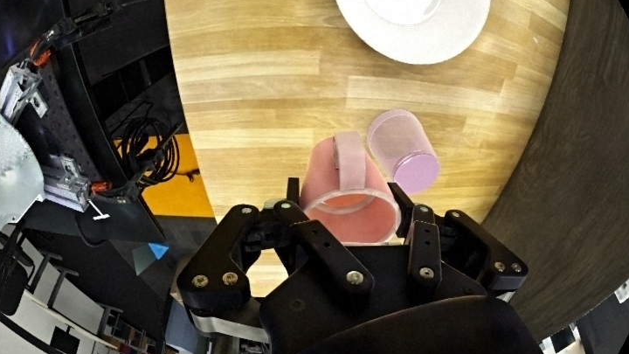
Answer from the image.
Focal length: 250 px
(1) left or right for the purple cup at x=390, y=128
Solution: Right
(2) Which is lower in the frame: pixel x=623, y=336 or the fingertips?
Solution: Pixel x=623, y=336
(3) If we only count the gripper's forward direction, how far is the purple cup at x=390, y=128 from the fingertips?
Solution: 0.107 m
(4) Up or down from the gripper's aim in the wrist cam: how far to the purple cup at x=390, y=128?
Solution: 0.023 m up
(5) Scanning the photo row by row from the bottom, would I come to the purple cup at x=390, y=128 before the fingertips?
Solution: No
